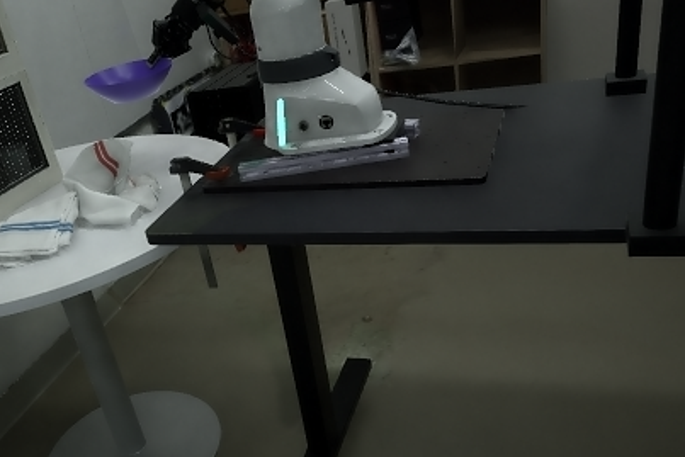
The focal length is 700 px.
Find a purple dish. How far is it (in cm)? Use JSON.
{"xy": [126, 87], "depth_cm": 147.1}
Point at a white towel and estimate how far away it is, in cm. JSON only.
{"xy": [29, 230], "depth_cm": 135.1}
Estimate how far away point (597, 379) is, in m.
1.81
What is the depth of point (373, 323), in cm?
224.5
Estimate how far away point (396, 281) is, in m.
2.44
